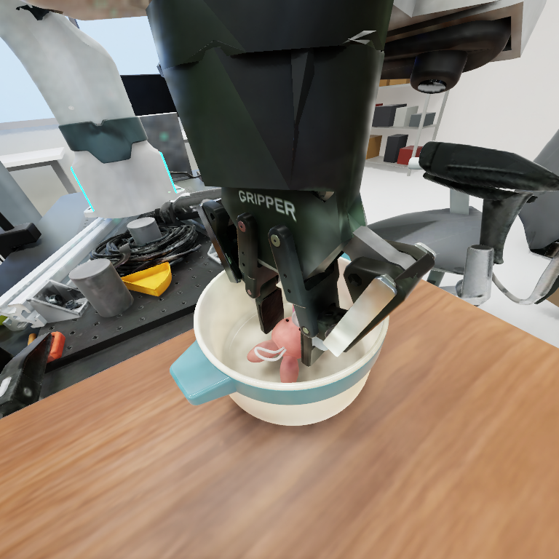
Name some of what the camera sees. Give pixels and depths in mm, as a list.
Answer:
- yellow quarter round tray (148, 284): 331 mm
- grey cylinder (96, 284): 264 mm

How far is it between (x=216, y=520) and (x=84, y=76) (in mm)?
502

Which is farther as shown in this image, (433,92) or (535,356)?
(535,356)

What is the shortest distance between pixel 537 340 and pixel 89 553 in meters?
0.315

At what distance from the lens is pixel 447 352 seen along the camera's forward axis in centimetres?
17.9

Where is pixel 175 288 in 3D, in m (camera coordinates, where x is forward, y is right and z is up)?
(0.328, -0.148, -0.013)

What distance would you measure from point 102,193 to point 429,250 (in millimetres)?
491

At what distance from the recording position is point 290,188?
0.074 meters

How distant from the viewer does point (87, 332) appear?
10.77 inches

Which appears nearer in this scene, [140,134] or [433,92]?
[433,92]

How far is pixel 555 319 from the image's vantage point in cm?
108.3

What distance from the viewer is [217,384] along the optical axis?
113 mm

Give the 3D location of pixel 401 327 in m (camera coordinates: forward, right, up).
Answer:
(0.200, 0.106, -0.042)

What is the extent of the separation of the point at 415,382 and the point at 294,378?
0.086 m

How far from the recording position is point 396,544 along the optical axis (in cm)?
10.5

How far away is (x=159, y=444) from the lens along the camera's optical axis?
145 millimetres

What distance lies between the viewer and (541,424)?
0.450 ft

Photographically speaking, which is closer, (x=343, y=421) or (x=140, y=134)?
(x=343, y=421)
